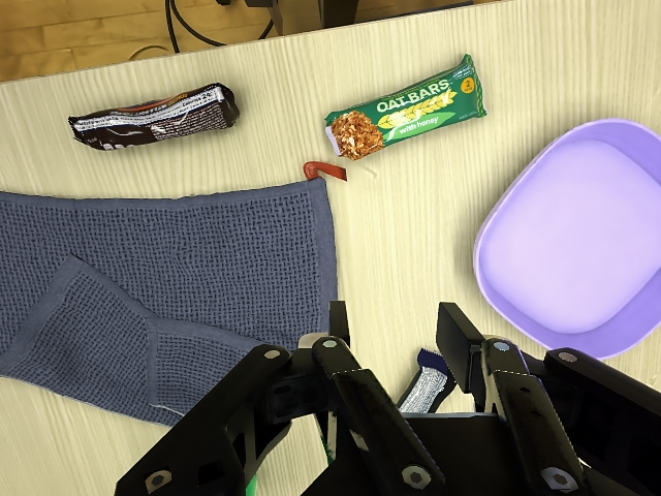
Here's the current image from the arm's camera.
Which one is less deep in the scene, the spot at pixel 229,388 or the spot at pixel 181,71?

The spot at pixel 229,388

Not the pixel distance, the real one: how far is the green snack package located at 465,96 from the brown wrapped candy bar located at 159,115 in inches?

9.1 inches

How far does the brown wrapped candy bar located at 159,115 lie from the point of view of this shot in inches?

10.9 inches

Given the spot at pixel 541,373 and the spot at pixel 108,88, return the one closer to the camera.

The spot at pixel 541,373

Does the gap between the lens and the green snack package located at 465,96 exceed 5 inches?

Yes

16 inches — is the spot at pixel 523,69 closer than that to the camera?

Yes

